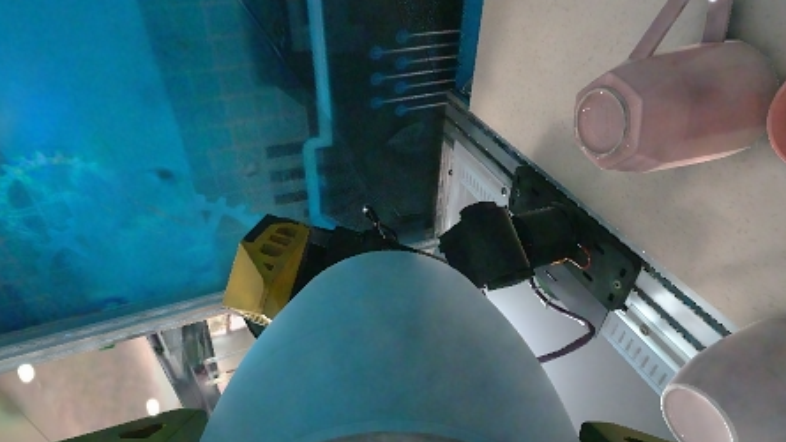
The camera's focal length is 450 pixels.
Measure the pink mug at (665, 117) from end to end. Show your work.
Real size: about 12.2 cm
Endpoints: (615, 171), (740, 40)
Size in the image = sqrt((740 - 615)^2 + (171 - 40)^2) = 181 px
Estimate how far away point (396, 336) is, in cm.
7.0
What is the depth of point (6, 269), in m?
0.617
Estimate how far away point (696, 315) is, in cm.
39.4
